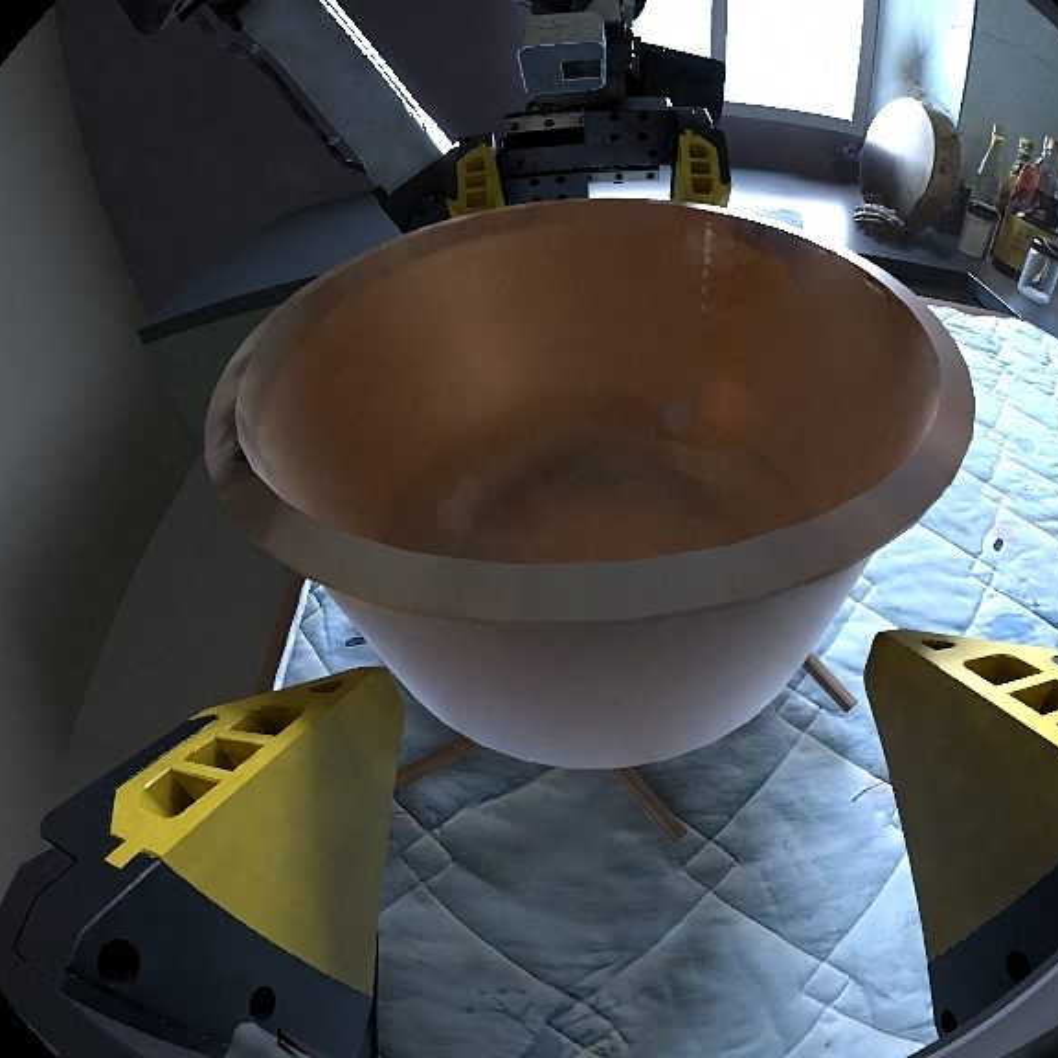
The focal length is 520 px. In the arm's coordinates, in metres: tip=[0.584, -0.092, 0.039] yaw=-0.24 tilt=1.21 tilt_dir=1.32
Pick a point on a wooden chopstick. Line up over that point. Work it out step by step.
Wooden chopstick: at (664, 818)
Spot straight below the gripper: (623, 801)
Error right in the picture ≈ 0.016 m
Error up in the picture ≈ -0.011 m
Picture right, in the arm's axes = (cos(yaw), sin(yaw)) = (cos(-0.24), sin(-0.24)) = (0.971, -0.238)
Picture up, in the arm's axes = (-sin(yaw), cos(yaw)) = (0.238, 0.971)
Move = error right * picture right + error up * picture up = 0.016 * (0.971, -0.238) + (-0.011) * (0.238, 0.971) = (0.013, -0.014) m
Target = tip + move = (0.584, -0.092) + (0.013, -0.014) = (0.597, -0.106) m
Distance to move = sqrt(0.013^2 + (-0.014)^2) = 0.019 m
Lined up already (within 0.02 m)? 0.019 < 0.02, so yes
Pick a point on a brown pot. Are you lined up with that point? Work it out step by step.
Brown pot: at (700, 386)
Spot straight below the gripper: (623, 801)
Error right in the picture ≈ 0.052 m
Error up in the picture ≈ 0.192 m
Picture right, in the arm's axes = (cos(yaw), sin(yaw)) = (cos(-0.24), sin(-0.24)) = (0.971, -0.238)
Picture up, in the arm's axes = (-sin(yaw), cos(yaw)) = (0.238, 0.971)
Move = error right * picture right + error up * picture up = 0.052 * (0.971, -0.238) + 0.192 * (0.238, 0.971) = (0.096, 0.174) m
Target = tip + move = (0.584, -0.092) + (0.096, 0.174) = (0.680, 0.082) m
Distance to move = sqrt(0.096^2 + 0.174^2) = 0.199 m
Lined up (within 0.02 m)? 0.199 >= 0.02, so no
